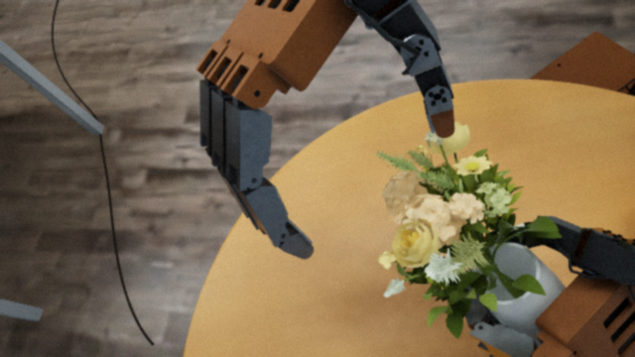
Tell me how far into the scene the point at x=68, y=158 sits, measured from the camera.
1.98 m
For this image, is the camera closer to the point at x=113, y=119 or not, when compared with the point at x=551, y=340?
no
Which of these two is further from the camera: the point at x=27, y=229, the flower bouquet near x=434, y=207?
the point at x=27, y=229
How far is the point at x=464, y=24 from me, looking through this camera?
1.82 m
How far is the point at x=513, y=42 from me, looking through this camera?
1.72 m
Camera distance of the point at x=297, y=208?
0.78 m
